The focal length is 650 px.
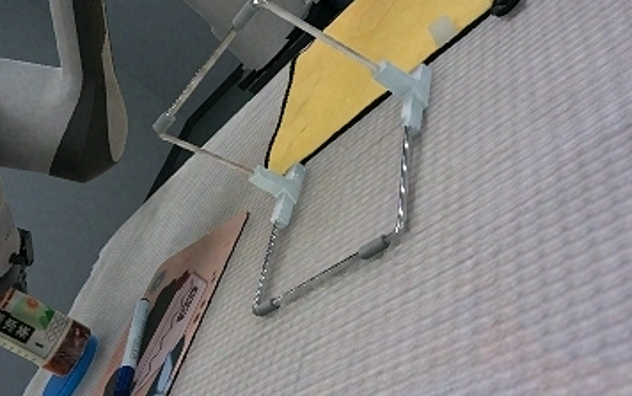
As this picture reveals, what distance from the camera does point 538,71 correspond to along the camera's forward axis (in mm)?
368

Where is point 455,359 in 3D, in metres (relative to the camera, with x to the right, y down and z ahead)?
(0.059, 0.069, 0.278)

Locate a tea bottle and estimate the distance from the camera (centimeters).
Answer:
[55,336], 73.2 centimeters

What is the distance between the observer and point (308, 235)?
483 mm

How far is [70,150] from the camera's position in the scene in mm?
550

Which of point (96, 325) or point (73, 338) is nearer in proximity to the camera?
point (73, 338)

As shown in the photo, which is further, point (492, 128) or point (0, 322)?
point (0, 322)

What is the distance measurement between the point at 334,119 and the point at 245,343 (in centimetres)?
22.3

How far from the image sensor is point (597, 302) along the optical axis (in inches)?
9.42

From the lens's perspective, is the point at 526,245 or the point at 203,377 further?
the point at 203,377

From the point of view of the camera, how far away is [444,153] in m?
0.40

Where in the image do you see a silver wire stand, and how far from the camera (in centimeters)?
(274, 183), 53.2 centimeters

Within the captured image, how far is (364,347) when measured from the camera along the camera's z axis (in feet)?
1.11

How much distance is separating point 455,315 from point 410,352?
0.091 feet

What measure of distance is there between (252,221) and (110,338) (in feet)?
0.92

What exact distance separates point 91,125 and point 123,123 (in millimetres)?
43

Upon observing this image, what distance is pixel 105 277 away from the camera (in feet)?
3.26

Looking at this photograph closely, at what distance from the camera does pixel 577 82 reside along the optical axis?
1.095 feet

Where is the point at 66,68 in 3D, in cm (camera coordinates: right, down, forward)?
(-20.5, -10.6, 53.4)
